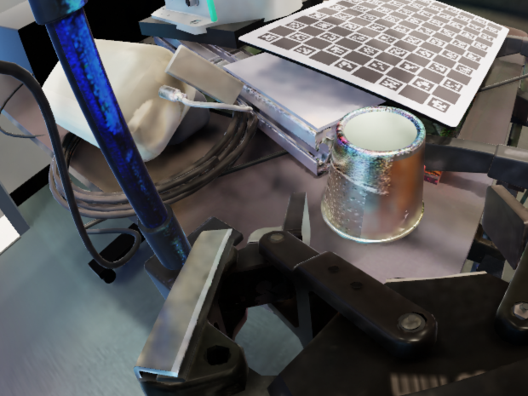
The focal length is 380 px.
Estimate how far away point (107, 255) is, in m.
1.031
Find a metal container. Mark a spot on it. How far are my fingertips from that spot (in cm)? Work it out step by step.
Where the fingertips would meet: pixel (396, 197), depth ≈ 17.1 cm
Metal container: pixel (368, 196), depth ≈ 22.1 cm
Forward = object depth - fingertip depth = 22.1 - 17.1 = 5.0 cm
Right of the fingertips ≈ -0.6 cm
Down from the fingertips ≈ 0.3 cm
Distance = √(forward² + right² + down²) = √(5.0² + (-0.6)² + 0.3²) = 5.0 cm
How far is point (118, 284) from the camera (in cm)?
107.4
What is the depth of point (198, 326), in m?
0.077
